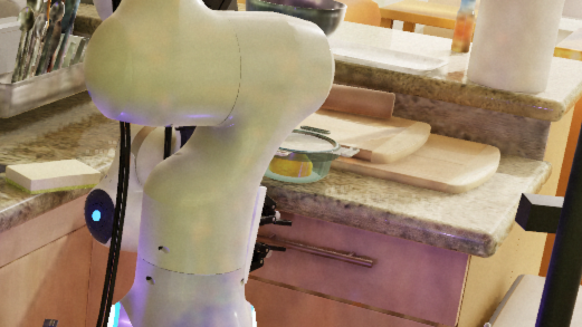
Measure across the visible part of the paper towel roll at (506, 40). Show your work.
Actual span ≈ 13.8 cm
Edge pixels: (473, 34), (554, 49)
Apparent span = √((554 − 473)² + (49 − 34)²) = 82 px
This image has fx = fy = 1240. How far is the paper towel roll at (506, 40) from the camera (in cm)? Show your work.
Distance from the camera = focal length × actual span ÷ apparent span = 1240 × 13.8 ÷ 82 = 208.7 cm
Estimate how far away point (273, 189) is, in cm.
184.6
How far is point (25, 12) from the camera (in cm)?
198.7
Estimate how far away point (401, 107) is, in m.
2.244
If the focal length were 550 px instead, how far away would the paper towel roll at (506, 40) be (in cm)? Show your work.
Distance from the camera = focal length × actual span ÷ apparent span = 550 × 13.8 ÷ 82 = 92.6 cm
